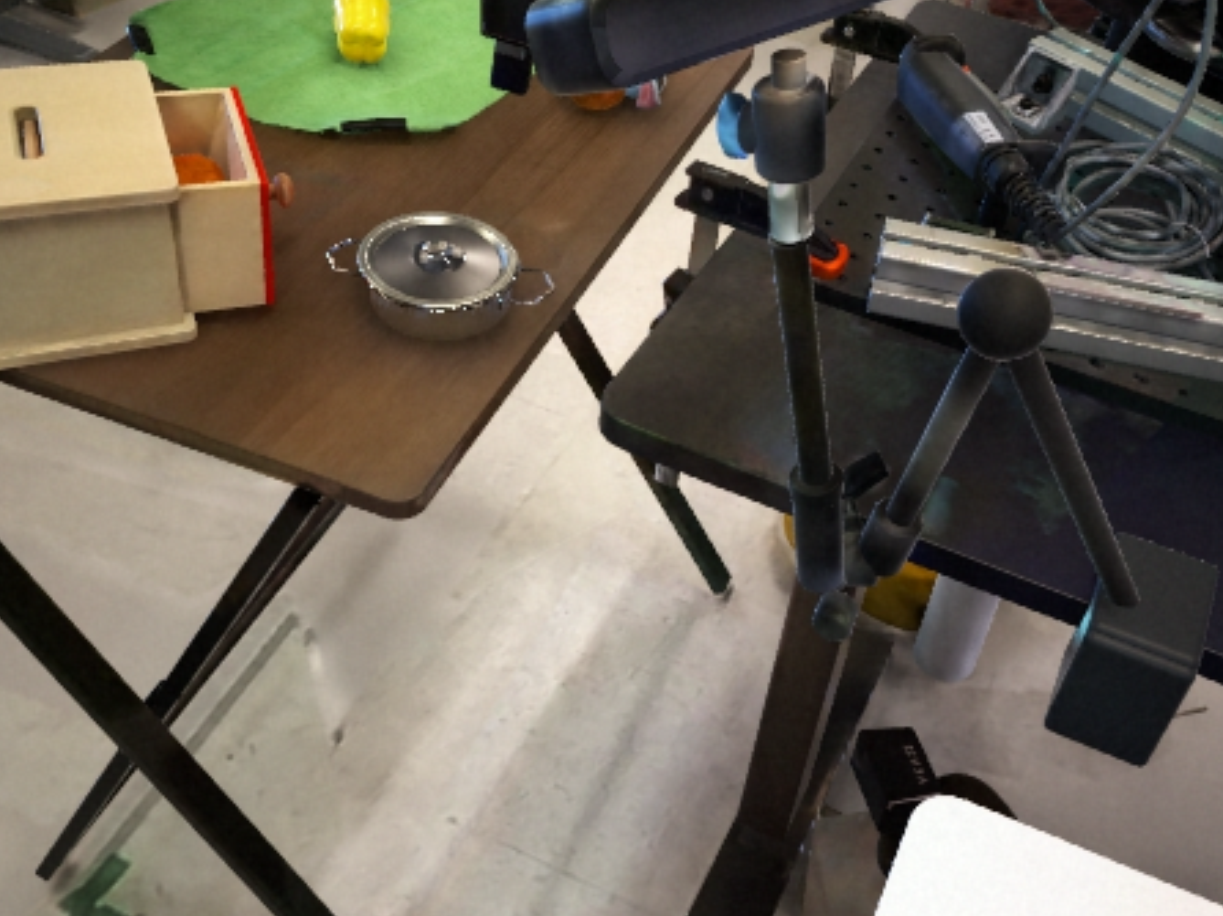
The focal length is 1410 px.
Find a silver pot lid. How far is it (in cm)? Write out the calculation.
Location: (398, 245)
Opposite edges: (357, 259), (515, 259)
Span in the image = 515 − 357 = 158 px
Actual span ≈ 9.8 cm
Distance from the camera = focal length × actual span / span in the image = 1410 × 9.8 / 158 = 87.5 cm
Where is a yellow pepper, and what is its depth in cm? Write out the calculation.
Location: (368, 6)
Opposite edges: (335, 24), (389, 24)
Span in the image = 389 − 335 = 54 px
Actual span ≈ 4.1 cm
Distance from the camera = focal length × actual span / span in the image = 1410 × 4.1 / 54 = 107.1 cm
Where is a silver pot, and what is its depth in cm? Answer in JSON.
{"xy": [464, 319], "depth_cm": 86.5}
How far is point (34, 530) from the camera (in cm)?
165.5
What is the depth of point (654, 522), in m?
1.764
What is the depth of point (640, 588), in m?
1.680
